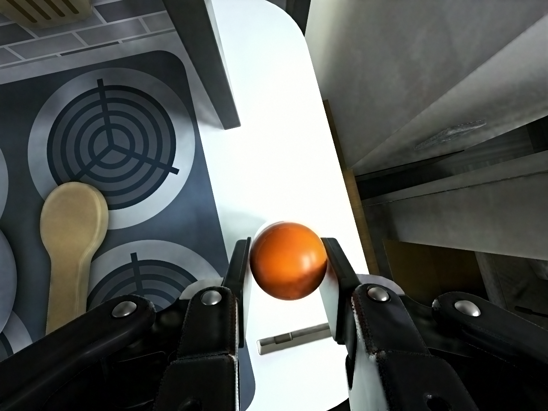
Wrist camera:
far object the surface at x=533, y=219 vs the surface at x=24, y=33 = surface at x=533, y=219
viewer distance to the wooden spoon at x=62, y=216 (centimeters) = 16.2
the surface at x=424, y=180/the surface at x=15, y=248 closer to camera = surface at x=15, y=248
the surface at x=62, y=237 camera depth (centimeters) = 16.0
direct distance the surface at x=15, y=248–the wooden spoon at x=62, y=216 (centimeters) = 4.6
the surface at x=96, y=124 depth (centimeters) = 17.8
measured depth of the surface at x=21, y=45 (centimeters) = 16.7
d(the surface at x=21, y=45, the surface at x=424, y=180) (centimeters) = 119.5
